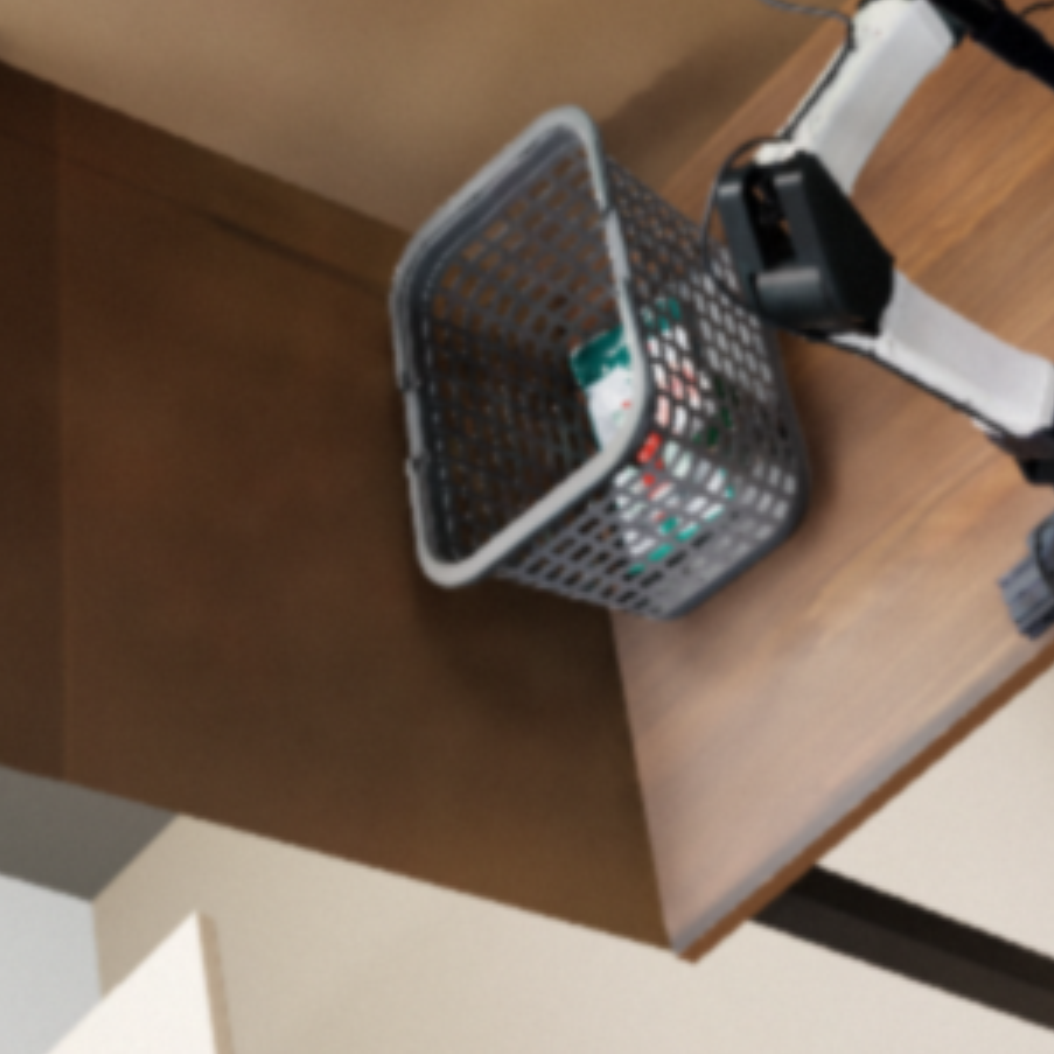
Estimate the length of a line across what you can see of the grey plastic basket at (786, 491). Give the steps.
Physical size ≈ 47.0 cm
Opposite edges: (431, 220), (708, 598)
Size in pixels = sqrt((708 - 431)^2 + (598 - 220)^2) = 469 px
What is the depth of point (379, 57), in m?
2.466
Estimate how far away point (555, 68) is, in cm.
252.5
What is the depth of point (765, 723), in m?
2.219
